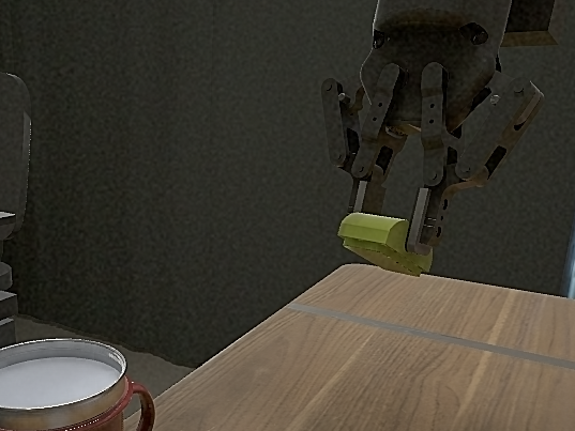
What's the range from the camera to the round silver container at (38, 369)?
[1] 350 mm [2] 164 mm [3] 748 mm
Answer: [1]
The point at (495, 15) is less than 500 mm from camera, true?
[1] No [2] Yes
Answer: [2]
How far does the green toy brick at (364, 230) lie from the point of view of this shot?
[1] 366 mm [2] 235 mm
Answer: [1]
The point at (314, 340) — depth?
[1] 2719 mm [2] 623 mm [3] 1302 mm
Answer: [2]
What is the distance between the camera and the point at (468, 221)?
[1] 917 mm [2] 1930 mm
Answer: [2]
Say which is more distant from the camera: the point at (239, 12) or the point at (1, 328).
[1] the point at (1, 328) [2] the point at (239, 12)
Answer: [2]
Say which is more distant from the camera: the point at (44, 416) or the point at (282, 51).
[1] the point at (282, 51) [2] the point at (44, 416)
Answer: [1]
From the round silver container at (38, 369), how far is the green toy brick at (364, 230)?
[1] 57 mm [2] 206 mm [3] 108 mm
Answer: [2]
